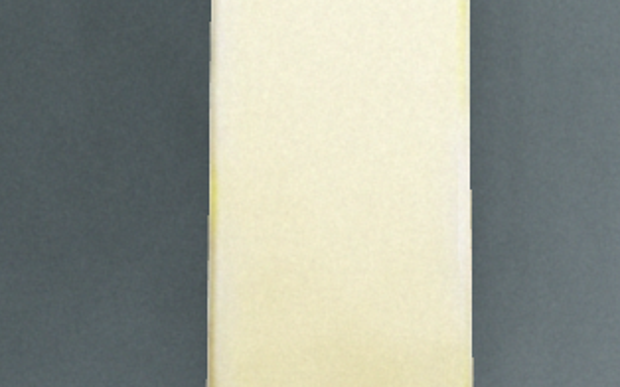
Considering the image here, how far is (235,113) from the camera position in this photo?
0.300 ft

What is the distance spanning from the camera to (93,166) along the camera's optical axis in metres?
0.166

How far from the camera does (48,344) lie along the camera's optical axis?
16.8 centimetres

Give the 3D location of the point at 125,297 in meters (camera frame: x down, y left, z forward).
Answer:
(0.013, 0.023, 0.167)

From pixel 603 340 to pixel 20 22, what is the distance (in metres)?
0.082

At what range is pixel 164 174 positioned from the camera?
0.166 m

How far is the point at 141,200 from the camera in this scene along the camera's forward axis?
0.166m

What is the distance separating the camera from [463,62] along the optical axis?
92 millimetres

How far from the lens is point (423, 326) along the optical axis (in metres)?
0.094

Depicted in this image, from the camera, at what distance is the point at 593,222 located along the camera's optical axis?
0.163 metres

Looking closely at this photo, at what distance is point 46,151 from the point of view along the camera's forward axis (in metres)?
0.166

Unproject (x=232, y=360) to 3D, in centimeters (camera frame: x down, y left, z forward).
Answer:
(1.2, 0.5, 9.3)

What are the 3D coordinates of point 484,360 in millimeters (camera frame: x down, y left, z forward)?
(21, -22, 164)
